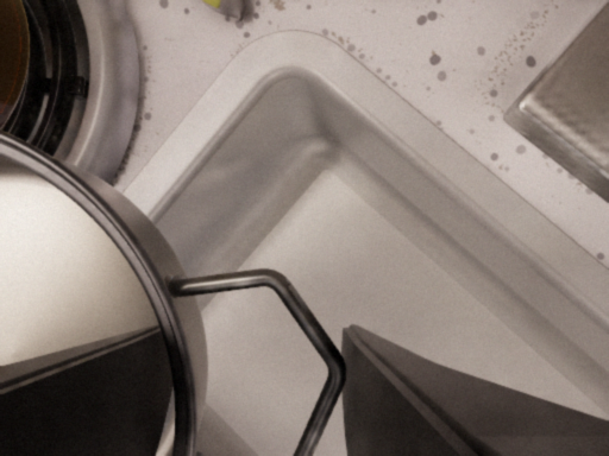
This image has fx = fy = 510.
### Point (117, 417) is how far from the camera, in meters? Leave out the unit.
0.067

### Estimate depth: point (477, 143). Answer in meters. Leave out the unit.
0.160

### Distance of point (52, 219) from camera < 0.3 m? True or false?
true

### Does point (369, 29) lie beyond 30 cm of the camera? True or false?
false

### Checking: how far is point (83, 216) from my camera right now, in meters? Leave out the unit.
0.109

